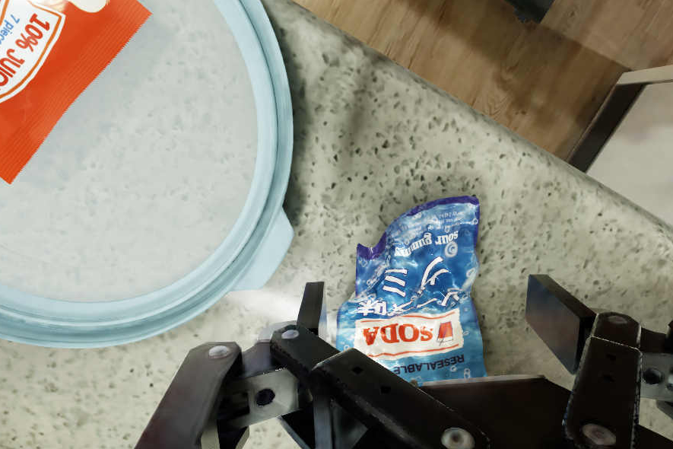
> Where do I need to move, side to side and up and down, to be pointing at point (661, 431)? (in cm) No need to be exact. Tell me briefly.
17 cm right and 12 cm down, roughly.
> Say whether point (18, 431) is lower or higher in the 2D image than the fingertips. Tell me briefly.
In the 2D image, point (18, 431) appears lower than the fingertips.
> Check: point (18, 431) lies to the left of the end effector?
yep
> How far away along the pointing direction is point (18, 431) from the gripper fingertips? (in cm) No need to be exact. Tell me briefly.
Close to 5 cm.
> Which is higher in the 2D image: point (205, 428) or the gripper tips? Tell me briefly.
In the 2D image, the gripper tips appear higher than point (205, 428).
